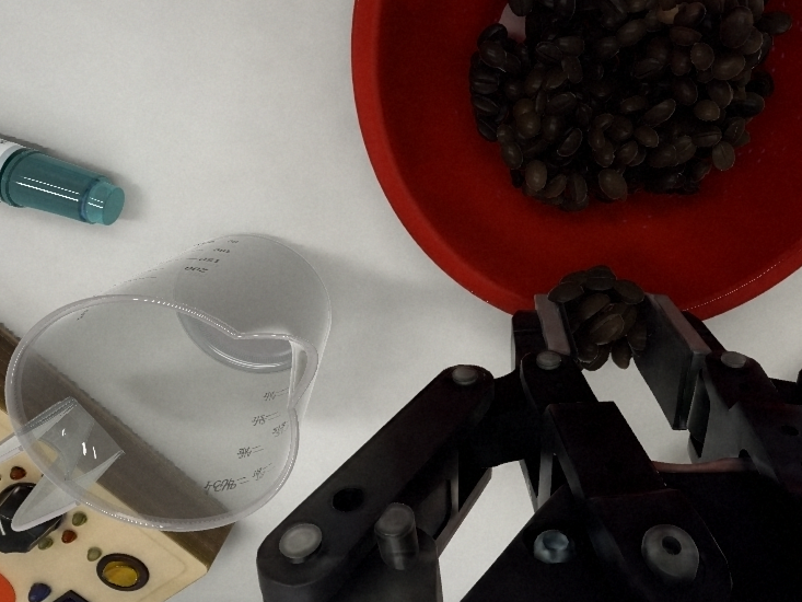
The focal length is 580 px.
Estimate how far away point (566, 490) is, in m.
0.090
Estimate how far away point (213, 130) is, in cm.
22.1
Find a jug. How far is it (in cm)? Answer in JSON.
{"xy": [195, 370], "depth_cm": 24.3}
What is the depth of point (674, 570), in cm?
6.5
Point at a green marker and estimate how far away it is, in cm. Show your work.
Location: (18, 165)
Endpoints: (11, 205), (30, 147)
Apparent span = sqrt((30 - 11)^2 + (205 - 147)^2) = 61 px
Physical span ≈ 2.2 cm
Distance from the camera = focal length * physical span / apparent span = 580 * 2.2 / 61 = 20.9 cm
